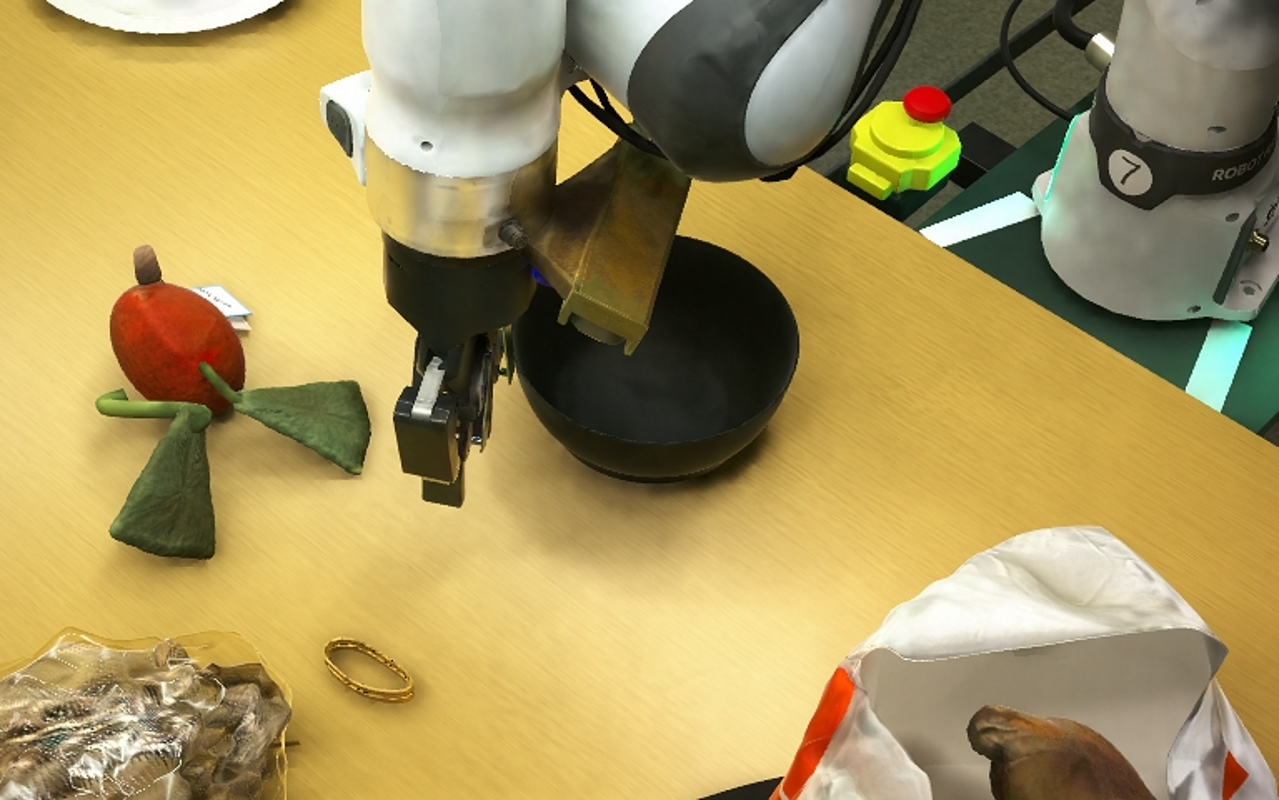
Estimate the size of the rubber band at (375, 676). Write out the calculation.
Actual size ≈ 5.6 cm
Edges: (324, 643), (409, 699)
Size in the image = √((409 - 324)² + (699 - 643)²) = 102 px
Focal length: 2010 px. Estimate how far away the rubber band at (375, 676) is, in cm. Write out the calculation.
Distance from the camera = focal length · actual size / size in the image = 2010 · 5.6 / 102 = 110.4 cm
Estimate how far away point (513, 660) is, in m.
1.101
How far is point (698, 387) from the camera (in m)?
1.233
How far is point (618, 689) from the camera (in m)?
1.092
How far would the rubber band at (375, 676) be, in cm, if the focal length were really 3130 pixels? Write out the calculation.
Distance from the camera = focal length · actual size / size in the image = 3130 · 5.6 / 102 = 171.8 cm
